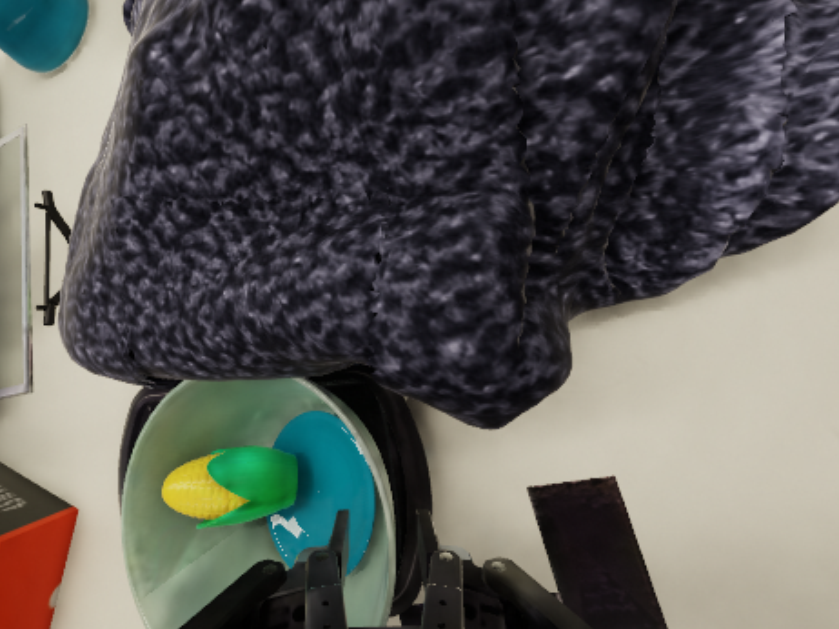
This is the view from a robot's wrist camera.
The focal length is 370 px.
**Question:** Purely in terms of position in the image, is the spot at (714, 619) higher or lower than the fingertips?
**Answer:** lower

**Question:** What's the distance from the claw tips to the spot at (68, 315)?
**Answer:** 211 millimetres

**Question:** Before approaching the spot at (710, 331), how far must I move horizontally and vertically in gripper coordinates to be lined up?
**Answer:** 182 millimetres right, then 99 millimetres up

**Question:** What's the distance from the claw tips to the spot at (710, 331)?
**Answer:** 208 millimetres

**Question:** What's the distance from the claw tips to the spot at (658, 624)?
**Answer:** 160 millimetres

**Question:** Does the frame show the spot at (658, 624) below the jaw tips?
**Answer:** yes

